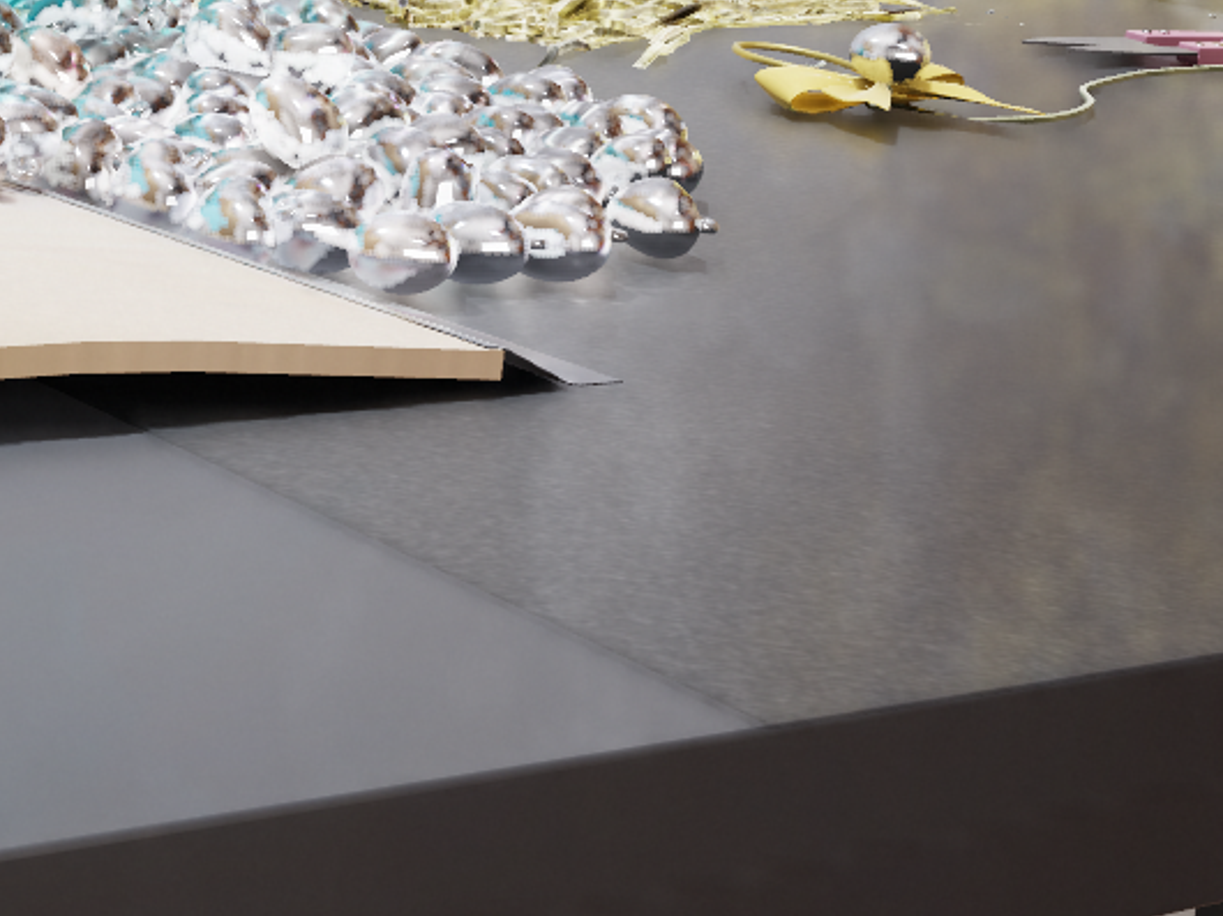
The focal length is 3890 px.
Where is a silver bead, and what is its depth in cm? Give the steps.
Position in the image: (421, 243)
Edges: (349, 252), (456, 252)
Span in the image = 456 - 349 = 107 px
Physical span ≈ 1.6 cm
Distance from the camera = focal length · physical span / span in the image = 3890 · 1.6 / 107 = 58.2 cm
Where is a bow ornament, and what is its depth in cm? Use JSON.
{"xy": [905, 49], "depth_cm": 77.1}
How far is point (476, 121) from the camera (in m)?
0.660
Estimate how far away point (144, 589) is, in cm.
41.6
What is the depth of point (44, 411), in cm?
48.3
